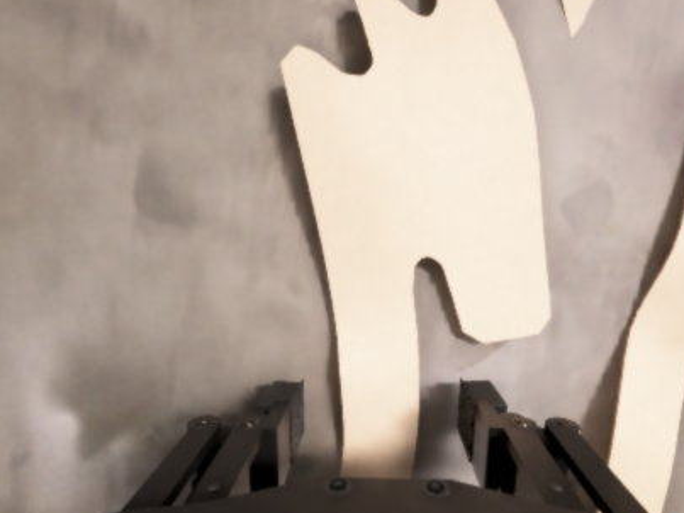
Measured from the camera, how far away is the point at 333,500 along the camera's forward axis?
2.47 inches

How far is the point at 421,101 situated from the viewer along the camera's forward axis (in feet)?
0.380

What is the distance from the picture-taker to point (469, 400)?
0.345 ft

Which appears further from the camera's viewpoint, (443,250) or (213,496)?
(443,250)

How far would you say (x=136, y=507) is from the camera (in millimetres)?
69

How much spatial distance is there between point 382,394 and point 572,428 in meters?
0.055

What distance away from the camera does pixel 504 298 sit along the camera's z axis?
0.403 feet

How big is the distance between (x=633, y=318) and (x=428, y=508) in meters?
0.103

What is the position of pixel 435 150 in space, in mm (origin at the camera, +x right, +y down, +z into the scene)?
(27, -29, 117)

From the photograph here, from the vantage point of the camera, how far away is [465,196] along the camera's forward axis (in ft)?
0.393

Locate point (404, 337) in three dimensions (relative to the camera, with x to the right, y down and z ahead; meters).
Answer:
(0.020, 0.025, 0.123)

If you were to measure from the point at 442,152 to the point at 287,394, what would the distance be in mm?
81

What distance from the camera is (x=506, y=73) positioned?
121 mm

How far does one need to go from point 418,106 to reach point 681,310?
103 mm

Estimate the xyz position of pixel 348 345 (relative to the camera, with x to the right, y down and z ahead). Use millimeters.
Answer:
(3, 28, 124)

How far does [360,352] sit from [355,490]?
0.195 feet

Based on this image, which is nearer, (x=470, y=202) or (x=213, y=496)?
(x=213, y=496)

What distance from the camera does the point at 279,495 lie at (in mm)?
65

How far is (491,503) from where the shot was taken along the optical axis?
6.0 cm

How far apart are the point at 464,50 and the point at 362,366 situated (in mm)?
96
